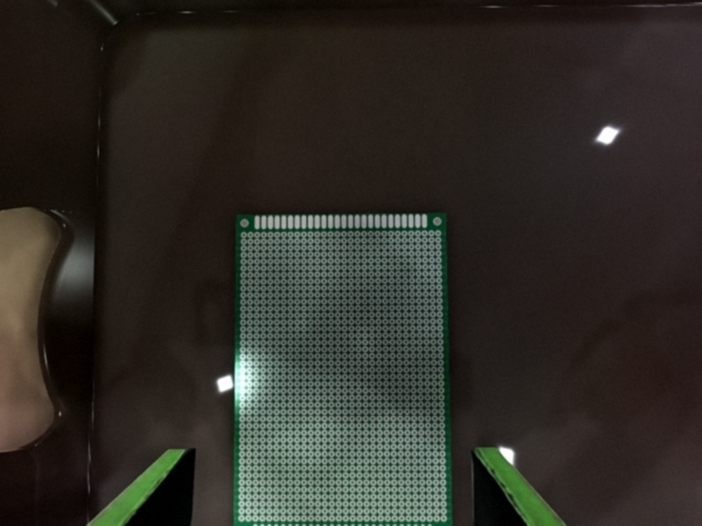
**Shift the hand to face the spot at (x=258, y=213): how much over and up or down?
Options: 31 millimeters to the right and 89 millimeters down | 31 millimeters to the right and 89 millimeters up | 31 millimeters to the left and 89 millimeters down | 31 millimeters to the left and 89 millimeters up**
31 millimeters to the left and 89 millimeters up

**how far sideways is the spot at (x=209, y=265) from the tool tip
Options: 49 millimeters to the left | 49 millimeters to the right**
49 millimeters to the left

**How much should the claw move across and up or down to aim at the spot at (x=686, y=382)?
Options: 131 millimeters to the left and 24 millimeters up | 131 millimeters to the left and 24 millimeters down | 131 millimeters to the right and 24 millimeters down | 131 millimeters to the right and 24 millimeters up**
131 millimeters to the right and 24 millimeters up

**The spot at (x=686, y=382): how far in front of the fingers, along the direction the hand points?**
6 millimeters

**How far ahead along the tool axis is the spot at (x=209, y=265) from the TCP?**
7 millimeters

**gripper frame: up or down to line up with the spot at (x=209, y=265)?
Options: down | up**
up

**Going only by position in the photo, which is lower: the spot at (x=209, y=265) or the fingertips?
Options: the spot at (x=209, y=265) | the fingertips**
the fingertips

